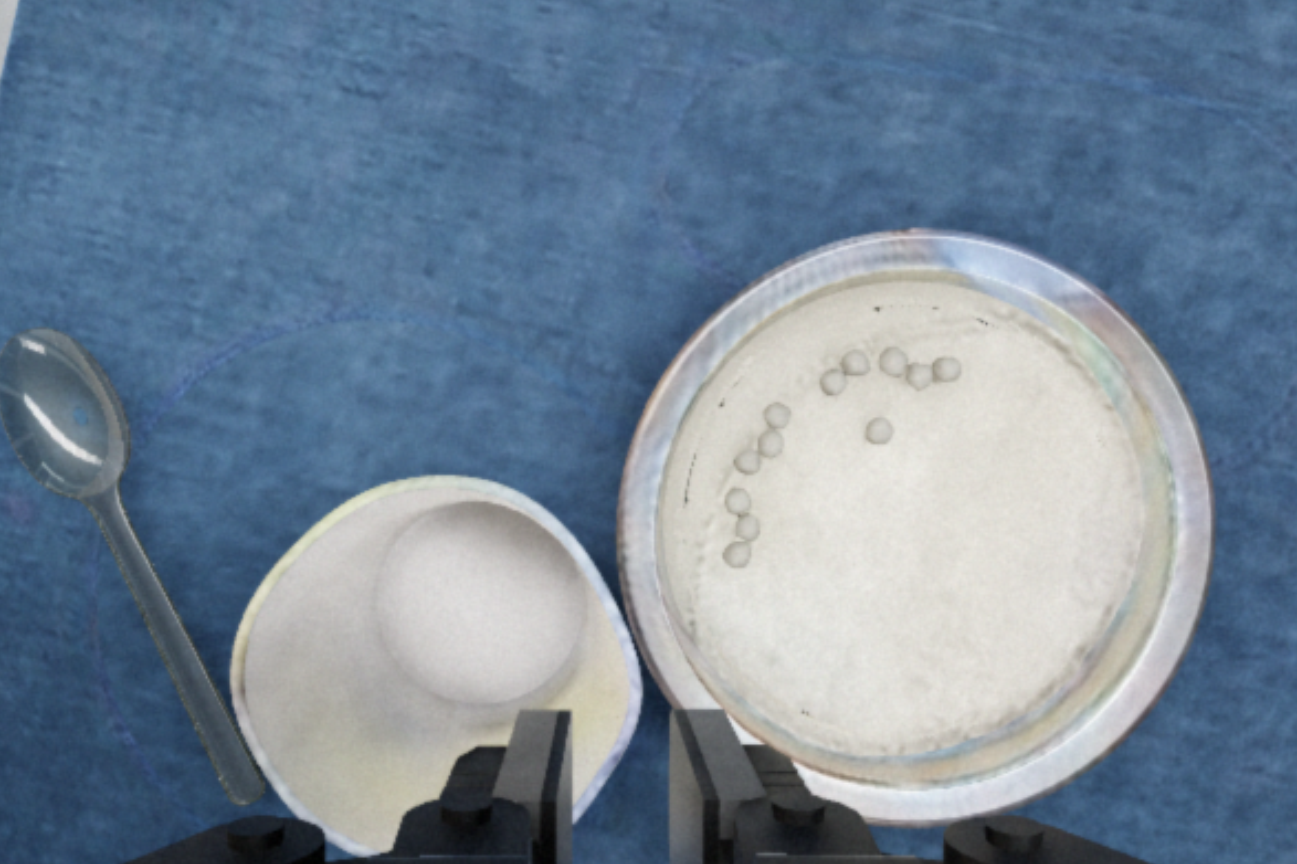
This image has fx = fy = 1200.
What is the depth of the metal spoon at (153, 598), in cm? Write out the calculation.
Actual size ~ 13.5 cm
Edges: (20, 331), (255, 801)
Apparent size = sqrt((255 - 20)**2 + (801 - 331)**2) = 525 px
Distance from the camera = focal length * actual size / apparent size = 1200 * 13.5 / 525 = 30.9 cm
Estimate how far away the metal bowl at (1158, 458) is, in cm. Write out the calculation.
Actual size ~ 13.5 cm
Edges: (672, 364), (1175, 676)
Apparent size = sqrt((1175 - 672)**2 + (676 - 364)**2) = 592 px
Distance from the camera = focal length * actual size / apparent size = 1200 * 13.5 / 592 = 27.4 cm
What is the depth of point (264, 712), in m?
0.234
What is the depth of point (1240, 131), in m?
0.303
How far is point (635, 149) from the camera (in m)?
0.305
